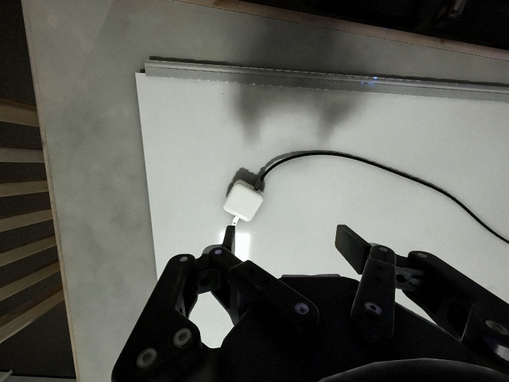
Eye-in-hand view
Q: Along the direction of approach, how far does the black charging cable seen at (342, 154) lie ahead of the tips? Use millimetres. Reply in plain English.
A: 98 mm or so.
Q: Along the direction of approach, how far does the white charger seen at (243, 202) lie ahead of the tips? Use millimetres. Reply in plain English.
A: 77 mm or so.
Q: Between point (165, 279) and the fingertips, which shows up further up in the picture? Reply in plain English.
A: In the picture, the fingertips appear further up.
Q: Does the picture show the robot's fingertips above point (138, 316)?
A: Yes.
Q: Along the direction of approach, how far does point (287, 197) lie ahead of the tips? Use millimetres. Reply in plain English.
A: 105 mm or so.
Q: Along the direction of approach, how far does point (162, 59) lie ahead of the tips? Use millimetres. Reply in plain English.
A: 113 mm or so.
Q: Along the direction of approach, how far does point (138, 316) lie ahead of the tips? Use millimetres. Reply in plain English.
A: 114 mm or so.
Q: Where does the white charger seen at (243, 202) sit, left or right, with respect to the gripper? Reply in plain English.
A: Left, I think.
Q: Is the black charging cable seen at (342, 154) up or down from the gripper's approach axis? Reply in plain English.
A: You'd move up.
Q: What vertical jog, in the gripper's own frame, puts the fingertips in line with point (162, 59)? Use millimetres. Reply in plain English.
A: Move the gripper 181 mm up.
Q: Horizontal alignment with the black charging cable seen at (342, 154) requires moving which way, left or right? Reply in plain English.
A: My answer: right.
